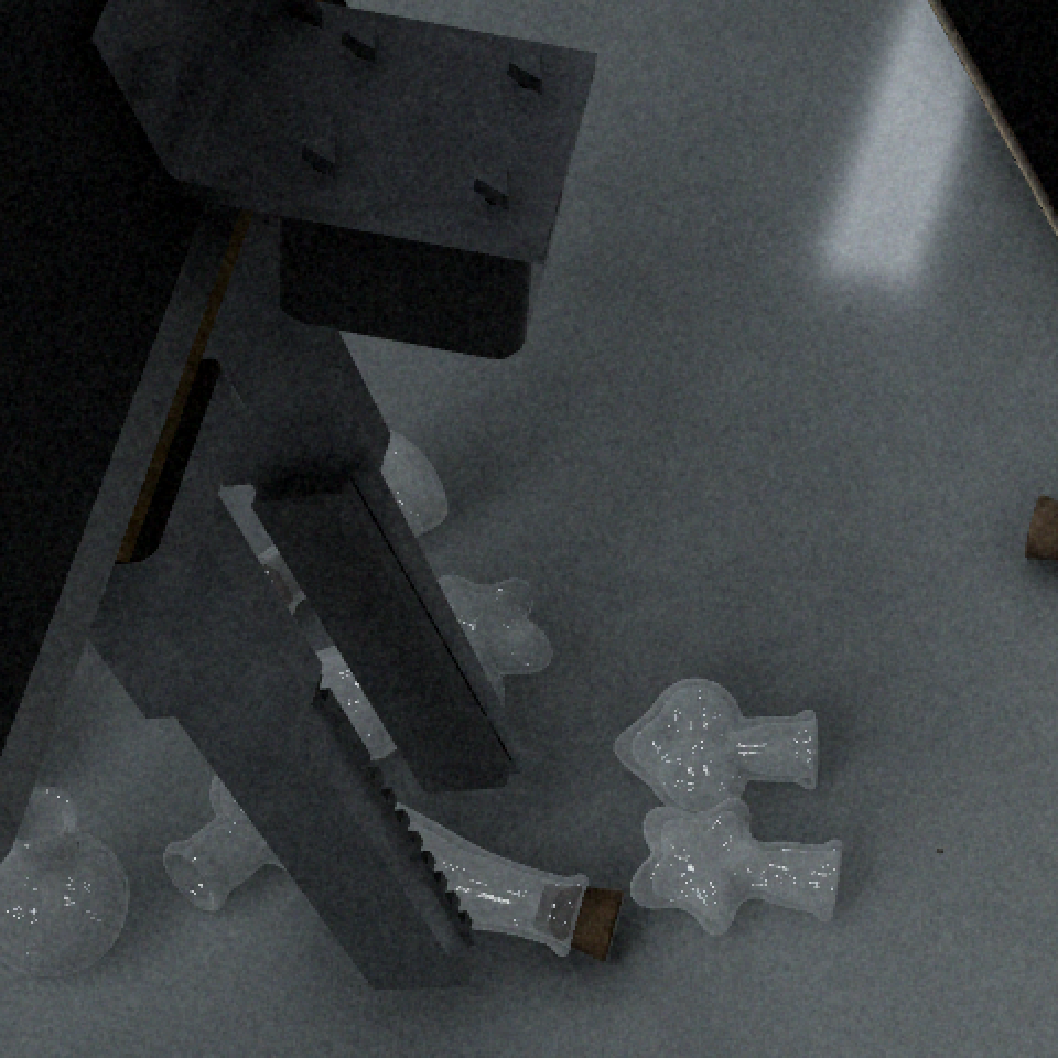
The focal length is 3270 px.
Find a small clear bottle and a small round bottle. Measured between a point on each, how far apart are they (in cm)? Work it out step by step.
Small clear bottle: pixel (706, 871), depth ≈ 40.0 cm
Small round bottle: pixel (67, 922), depth ≈ 38.8 cm
Offset across the image ≈ 7.6 cm
Depth offset = 40.0 - 38.8 = 1.2 cm
Distance = √(offset across the image² + depth offset²) = √(7.6² + 1.2²) = 7.7 cm
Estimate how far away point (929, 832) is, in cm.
41.8
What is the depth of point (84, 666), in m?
0.434
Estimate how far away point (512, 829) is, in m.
0.416
